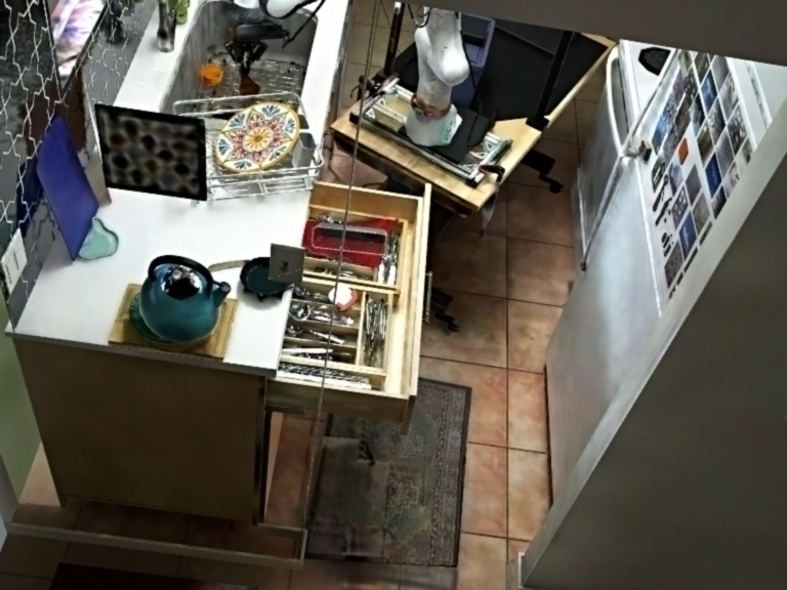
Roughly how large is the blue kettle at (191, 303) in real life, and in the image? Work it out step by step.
True size ≈ 20.0 cm
Edges: (142, 284), (220, 315)
Apparent size = sqrt((220 - 142)^2 + (315 - 284)^2) = 84 px
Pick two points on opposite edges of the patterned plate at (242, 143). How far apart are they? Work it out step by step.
True size ≈ 26.4 cm
Edges: (216, 157), (298, 117)
Apparent size = sqrt((298 - 216)^2 + (157 - 117)^2) = 91 px
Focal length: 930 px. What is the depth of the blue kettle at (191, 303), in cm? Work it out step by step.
Depth = focal length * true size / apparent size = 930 * 20.0 / 84 = 221.4 cm
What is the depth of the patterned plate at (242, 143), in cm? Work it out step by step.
Depth = focal length * true size / apparent size = 930 * 26.4 / 91 = 269.8 cm
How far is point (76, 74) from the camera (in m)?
2.459
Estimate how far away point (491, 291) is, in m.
3.821
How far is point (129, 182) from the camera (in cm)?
185.7
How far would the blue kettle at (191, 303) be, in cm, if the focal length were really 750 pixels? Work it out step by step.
Depth = focal length * true size / apparent size = 750 * 20.0 / 84 = 178.6 cm
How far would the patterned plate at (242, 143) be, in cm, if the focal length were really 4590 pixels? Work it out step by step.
Depth = focal length * true size / apparent size = 4590 * 26.4 / 91 = 1331.6 cm
